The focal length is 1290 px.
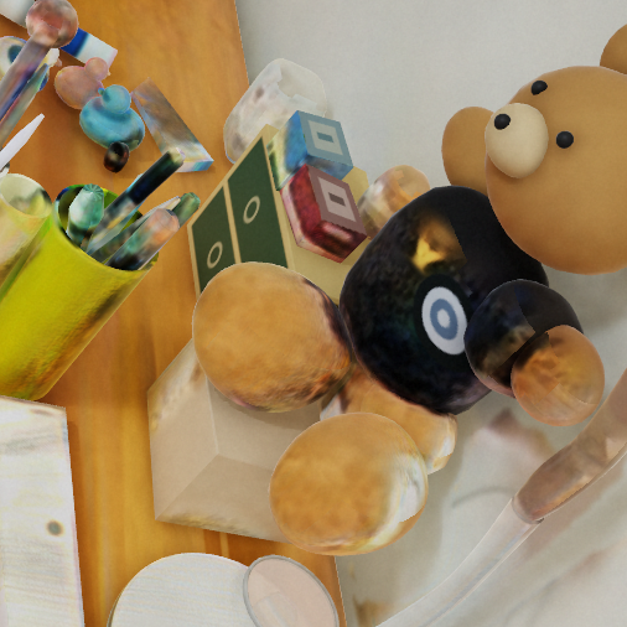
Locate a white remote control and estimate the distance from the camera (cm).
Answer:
(36, 576), 66.5 cm

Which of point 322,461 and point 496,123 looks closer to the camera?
point 496,123

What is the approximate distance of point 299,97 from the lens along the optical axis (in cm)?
101.9

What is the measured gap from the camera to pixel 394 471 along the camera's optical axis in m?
0.70

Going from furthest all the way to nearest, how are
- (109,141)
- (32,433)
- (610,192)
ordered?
(109,141) → (32,433) → (610,192)

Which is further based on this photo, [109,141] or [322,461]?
[109,141]

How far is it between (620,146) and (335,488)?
0.748 ft

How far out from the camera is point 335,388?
0.79 metres

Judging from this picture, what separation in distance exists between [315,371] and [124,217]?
0.14 metres

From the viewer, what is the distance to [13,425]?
722mm

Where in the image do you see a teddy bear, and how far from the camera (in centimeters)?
(482, 294), 71.0 centimeters

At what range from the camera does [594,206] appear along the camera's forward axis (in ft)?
2.09

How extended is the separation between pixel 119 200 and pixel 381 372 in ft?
0.60

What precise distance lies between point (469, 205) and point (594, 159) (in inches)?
4.75

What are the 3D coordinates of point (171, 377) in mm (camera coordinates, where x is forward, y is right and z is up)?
(805, -89, -40)

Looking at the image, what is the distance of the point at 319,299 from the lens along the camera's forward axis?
2.470ft

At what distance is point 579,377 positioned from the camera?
65.7 cm

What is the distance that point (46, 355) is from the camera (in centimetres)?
72.9

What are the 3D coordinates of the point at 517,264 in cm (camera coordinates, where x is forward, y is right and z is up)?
(72.3, 11.4, 2.7)
